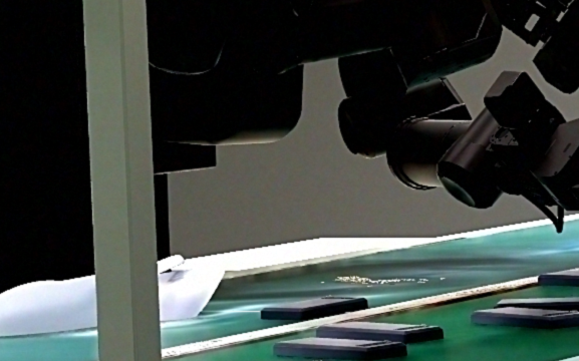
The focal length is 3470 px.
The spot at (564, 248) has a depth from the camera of 393 centimeters.
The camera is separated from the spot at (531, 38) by 343 centimeters.
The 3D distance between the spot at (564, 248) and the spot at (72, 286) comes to 90 centimeters.
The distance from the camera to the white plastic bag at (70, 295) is 318 centimeters.
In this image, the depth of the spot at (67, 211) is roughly 373 centimeters.
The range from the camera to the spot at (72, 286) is 319 centimeters.
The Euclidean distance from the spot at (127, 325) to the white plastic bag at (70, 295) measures 102 centimeters.
